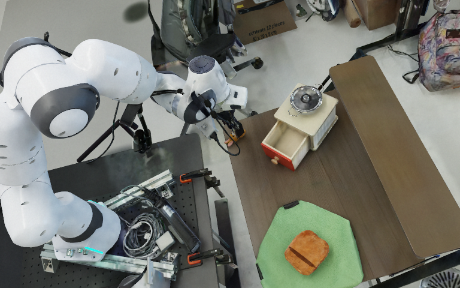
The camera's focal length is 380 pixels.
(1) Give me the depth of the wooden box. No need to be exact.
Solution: 128 cm
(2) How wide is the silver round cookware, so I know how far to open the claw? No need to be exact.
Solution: 10 cm
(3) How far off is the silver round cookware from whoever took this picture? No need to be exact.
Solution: 118 cm
